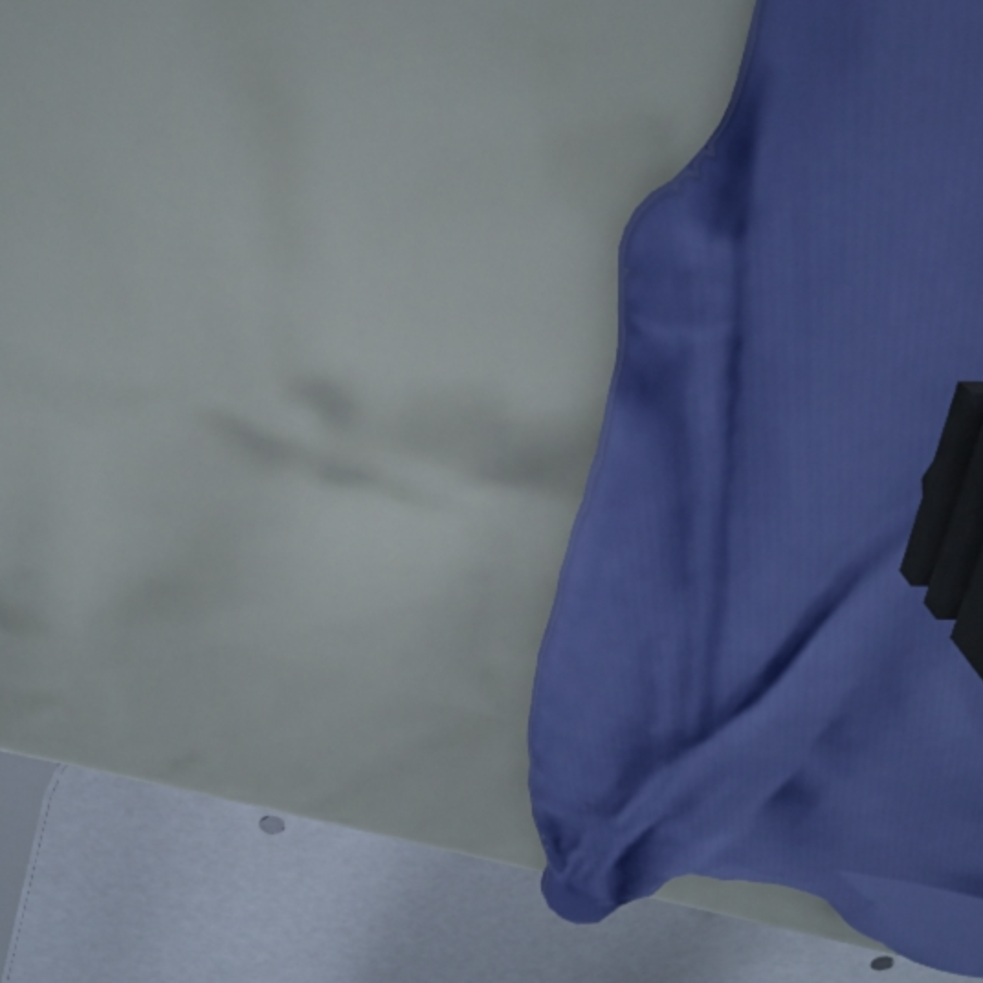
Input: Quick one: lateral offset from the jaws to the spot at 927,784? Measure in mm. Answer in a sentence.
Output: Measured left/right from the fingertips, the spot at 927,784 sits 113 mm right.
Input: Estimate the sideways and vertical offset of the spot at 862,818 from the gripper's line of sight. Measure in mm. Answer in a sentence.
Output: The gripper is lined up with the spot at 862,818 once it moves 101 mm right and 137 mm down.
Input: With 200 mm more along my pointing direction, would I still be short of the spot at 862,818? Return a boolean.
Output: False
